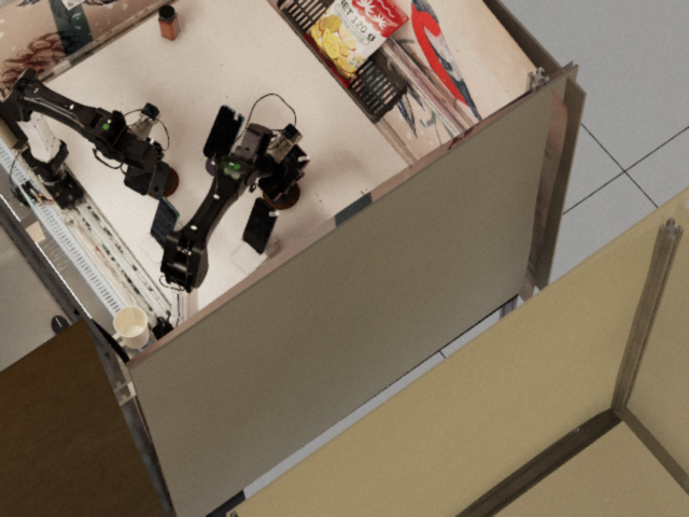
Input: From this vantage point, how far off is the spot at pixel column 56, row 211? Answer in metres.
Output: The camera sees the spot at pixel column 56, row 211 at a depth of 4.59m.
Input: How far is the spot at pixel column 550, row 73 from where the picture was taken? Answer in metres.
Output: The distance between the lens and the spot at pixel column 550, row 73 is 3.69m.
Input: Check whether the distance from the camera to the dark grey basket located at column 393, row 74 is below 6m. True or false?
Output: True.
